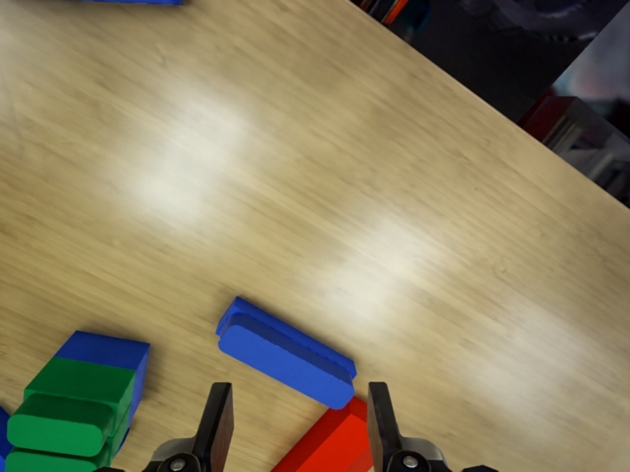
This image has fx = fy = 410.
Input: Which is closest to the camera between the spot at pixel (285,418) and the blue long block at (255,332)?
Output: the blue long block at (255,332)
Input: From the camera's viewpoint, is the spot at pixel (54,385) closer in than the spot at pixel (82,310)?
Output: yes
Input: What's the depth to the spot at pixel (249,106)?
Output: 30.9 centimeters
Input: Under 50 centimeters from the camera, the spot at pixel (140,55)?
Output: yes
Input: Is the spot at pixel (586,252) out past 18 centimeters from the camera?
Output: yes
